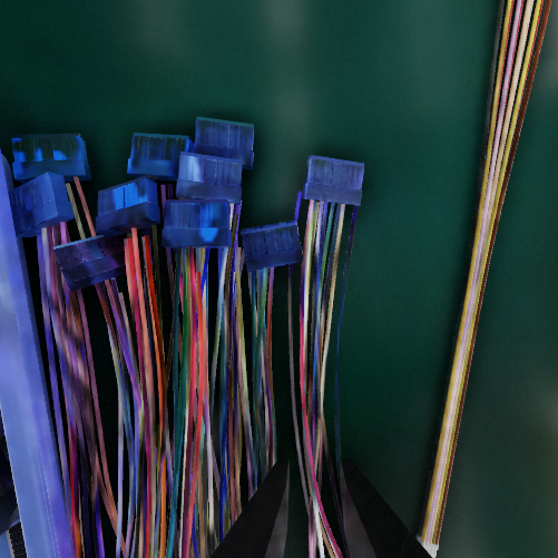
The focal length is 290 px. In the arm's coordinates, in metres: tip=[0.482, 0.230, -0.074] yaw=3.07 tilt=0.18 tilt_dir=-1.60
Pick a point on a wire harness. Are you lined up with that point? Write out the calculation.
Wire harness: at (30, 206)
Spot straight below the gripper: (314, 457)
Error right in the image ~ -0.098 m
Error up in the image ~ 0.094 m
Image right, in the arm's axes = (cos(yaw), sin(yaw)) = (cos(3.07), sin(3.07)) = (-0.997, 0.072)
Image up, in the arm's axes = (-sin(yaw), cos(yaw)) = (-0.072, -0.997)
Move = error right * image right + error up * image up = -0.098 * (-0.997, 0.072) + 0.094 * (-0.072, -0.997) = (0.091, -0.101) m
Target = tip + move = (0.482, 0.230) + (0.091, -0.101) = (0.573, 0.129) m
Distance to move = sqrt(0.091**2 + (-0.101)**2) = 0.136 m
Lined up (within 0.02 m)? 0.136 >= 0.02, so no
